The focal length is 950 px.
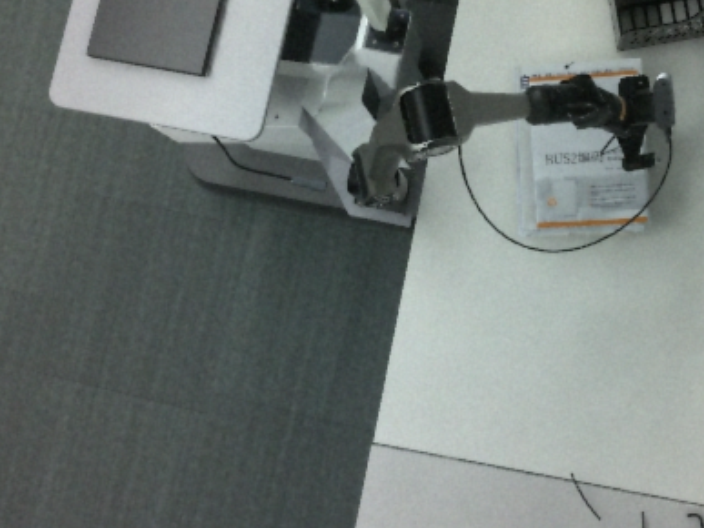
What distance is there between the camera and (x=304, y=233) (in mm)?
2524

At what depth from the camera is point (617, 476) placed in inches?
61.94

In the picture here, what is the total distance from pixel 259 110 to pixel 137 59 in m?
0.25

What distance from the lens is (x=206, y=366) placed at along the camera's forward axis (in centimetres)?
254.4

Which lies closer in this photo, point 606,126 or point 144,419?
point 606,126

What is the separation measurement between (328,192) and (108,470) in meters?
0.96

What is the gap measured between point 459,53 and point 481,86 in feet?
0.24

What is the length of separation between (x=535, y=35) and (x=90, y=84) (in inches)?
32.31

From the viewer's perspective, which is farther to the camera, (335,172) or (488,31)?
(335,172)

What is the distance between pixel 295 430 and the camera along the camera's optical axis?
2473 mm

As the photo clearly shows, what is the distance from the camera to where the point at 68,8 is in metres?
2.75

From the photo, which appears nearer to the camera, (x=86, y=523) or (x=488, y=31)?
(x=488, y=31)

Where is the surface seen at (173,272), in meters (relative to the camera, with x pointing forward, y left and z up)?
(2.592, 0.474, -0.021)

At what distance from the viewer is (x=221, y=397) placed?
2.53 meters

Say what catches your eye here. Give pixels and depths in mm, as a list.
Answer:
- white book (522, 81): 1613 mm
- laptop (166, 19): 1749 mm

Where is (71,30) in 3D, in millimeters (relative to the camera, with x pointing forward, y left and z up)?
(1809, 519, 435)

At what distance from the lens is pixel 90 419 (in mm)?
2599

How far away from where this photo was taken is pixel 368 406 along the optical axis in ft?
8.00
